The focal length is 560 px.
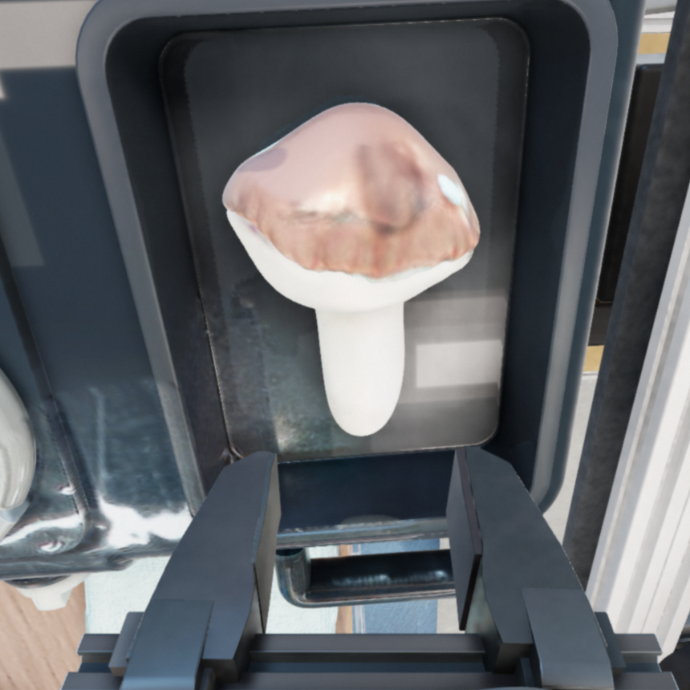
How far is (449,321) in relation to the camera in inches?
6.52

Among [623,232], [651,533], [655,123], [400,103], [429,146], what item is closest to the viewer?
[429,146]

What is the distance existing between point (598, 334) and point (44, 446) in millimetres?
714

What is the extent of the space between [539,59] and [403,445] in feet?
0.379

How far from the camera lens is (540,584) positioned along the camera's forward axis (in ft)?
0.305

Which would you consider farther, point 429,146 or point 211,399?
point 211,399

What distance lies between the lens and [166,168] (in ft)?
0.455

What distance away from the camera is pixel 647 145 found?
0.661ft

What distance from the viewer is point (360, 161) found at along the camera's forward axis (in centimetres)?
10.7

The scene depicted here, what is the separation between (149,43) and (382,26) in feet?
0.170

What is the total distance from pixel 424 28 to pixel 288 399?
0.106m

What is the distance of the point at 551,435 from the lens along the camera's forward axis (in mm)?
147

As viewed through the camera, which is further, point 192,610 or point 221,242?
point 221,242

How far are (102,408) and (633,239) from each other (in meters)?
0.193

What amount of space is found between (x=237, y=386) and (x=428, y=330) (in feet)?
0.197

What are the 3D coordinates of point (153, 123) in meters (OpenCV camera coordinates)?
(-0.043, -0.050, 0.132)

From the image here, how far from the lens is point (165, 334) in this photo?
0.131 meters

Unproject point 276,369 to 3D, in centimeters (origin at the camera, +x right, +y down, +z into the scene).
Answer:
(-2.1, 0.8, 17.1)

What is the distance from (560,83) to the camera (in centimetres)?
12.1

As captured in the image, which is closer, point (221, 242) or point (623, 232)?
point (221, 242)

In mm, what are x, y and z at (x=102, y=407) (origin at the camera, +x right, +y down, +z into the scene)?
(-60, 16, 141)

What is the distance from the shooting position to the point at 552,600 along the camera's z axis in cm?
9.0

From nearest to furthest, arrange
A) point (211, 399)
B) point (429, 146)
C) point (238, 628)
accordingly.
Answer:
point (238, 628), point (429, 146), point (211, 399)
